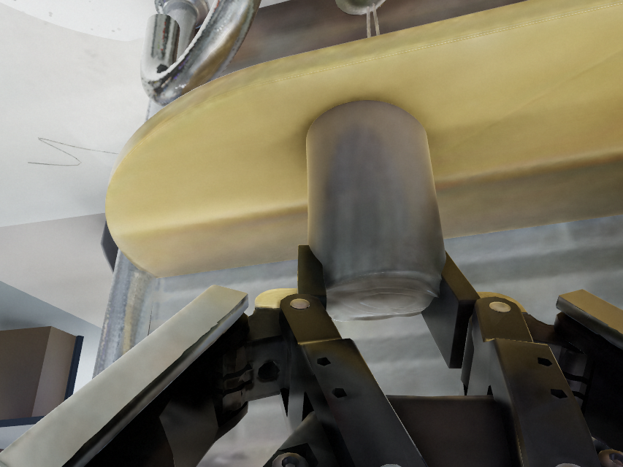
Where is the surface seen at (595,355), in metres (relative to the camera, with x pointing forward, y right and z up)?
(0.112, 0.062, -0.027)

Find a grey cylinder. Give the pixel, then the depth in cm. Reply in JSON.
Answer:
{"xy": [361, 189], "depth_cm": 15.0}

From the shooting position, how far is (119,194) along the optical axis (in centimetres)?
21.6

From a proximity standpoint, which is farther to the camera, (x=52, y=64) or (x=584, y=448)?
(x=52, y=64)

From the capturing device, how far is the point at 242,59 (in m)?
0.406

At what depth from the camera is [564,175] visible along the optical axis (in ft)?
0.692

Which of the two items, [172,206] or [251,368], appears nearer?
[251,368]

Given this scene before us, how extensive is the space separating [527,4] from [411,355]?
0.525 ft

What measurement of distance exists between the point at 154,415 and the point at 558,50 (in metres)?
0.145

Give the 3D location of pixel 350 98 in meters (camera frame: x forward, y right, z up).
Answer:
(0.166, 0.013, 0.044)

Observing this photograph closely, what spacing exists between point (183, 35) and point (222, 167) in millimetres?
238

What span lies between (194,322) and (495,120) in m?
0.129

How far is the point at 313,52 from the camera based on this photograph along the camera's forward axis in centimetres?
15.8

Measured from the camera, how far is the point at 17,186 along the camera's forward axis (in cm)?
169.7

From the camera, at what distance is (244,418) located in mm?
253

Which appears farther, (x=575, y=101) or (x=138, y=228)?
(x=138, y=228)

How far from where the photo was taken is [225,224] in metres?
0.242

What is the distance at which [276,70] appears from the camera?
0.522 ft
